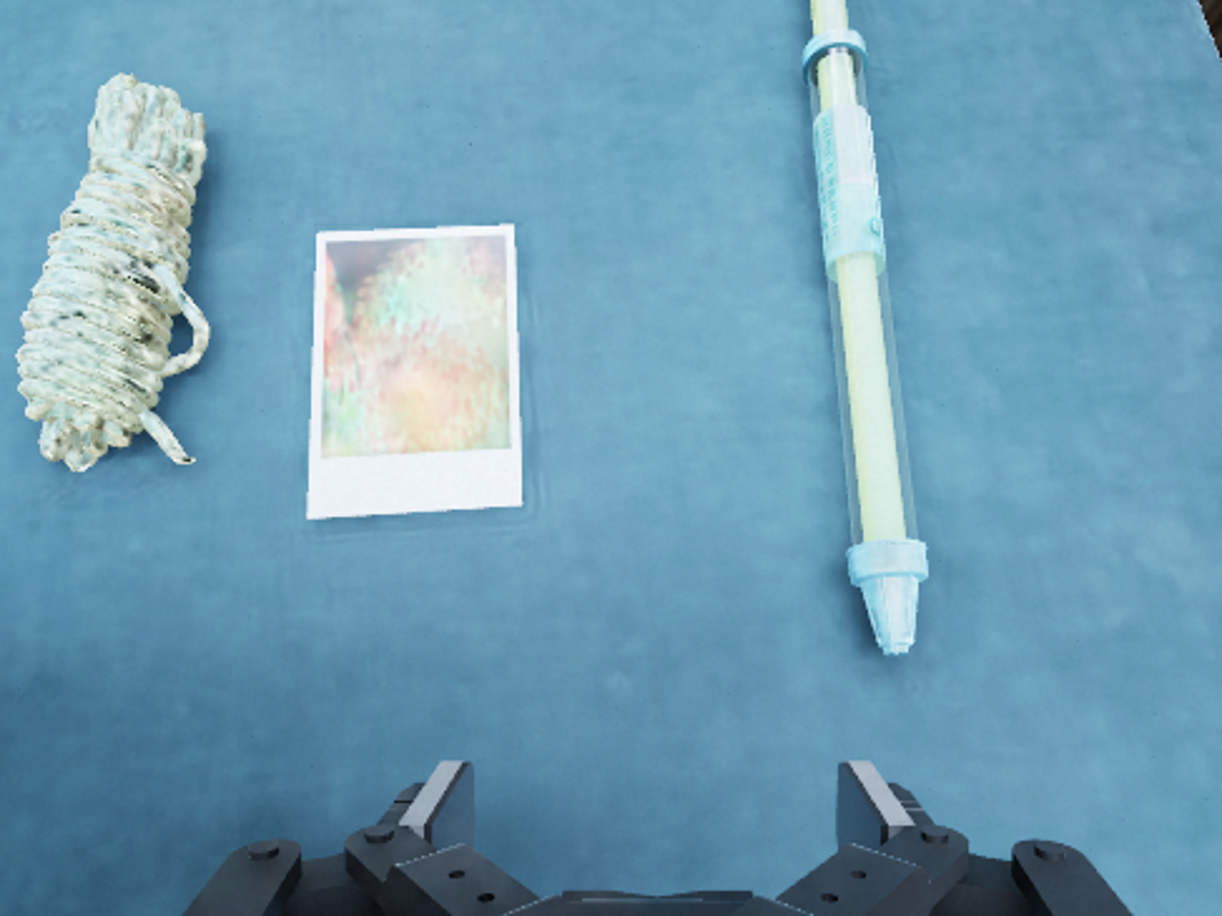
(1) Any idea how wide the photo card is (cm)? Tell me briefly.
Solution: The real-world width of the photo card is close to 9.1 cm.
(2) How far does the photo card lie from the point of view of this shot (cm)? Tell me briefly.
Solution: From the lens, the photo card is about 38.0 cm away.
